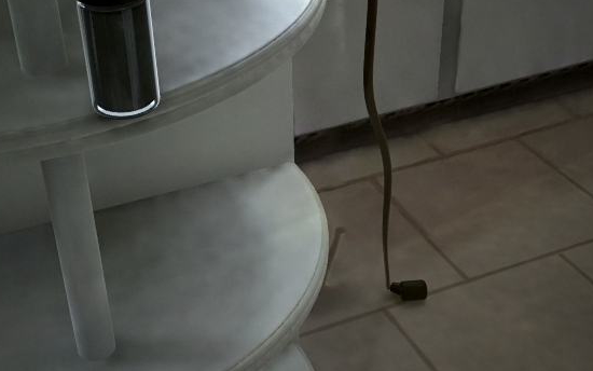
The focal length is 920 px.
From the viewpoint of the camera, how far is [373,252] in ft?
4.709

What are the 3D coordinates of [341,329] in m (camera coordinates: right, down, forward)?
(0.062, 0.202, 1.291)

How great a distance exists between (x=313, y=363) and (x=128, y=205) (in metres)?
0.408

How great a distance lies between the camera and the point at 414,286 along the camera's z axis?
4.341 ft

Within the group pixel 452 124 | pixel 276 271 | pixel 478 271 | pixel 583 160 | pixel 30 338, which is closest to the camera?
pixel 30 338

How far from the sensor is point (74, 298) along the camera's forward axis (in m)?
0.726

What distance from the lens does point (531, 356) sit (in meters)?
1.243

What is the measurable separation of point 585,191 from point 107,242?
37.37 inches

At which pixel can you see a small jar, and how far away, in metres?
(130, 79), 0.546 metres

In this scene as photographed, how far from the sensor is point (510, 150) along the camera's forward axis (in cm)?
168.2

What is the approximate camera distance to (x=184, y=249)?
0.888m

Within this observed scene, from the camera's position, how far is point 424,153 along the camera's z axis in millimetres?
1677

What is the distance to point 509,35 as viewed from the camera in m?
1.685

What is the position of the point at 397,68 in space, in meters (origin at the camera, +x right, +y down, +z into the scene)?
(0.176, -0.205, 1.616)

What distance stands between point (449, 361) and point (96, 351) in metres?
0.613

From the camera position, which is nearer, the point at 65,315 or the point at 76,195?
the point at 76,195

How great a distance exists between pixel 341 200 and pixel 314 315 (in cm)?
29.5

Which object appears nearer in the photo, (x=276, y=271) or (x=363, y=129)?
(x=276, y=271)
